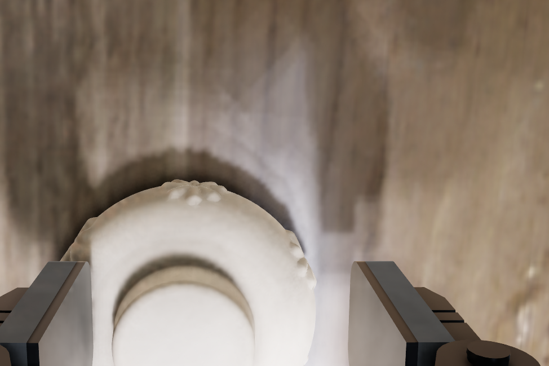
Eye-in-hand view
Q1. Give the lateral move that would center the gripper on pixel <368, 65>.
A1. 1.2 in right

Q2. you need to point at pixel <368, 65> - up or down in your camera picture?
A2. Up

Q3. Robot self-check: advance 2.4 in in gripper direction; still short of pixel <368, 65>?
A3. No

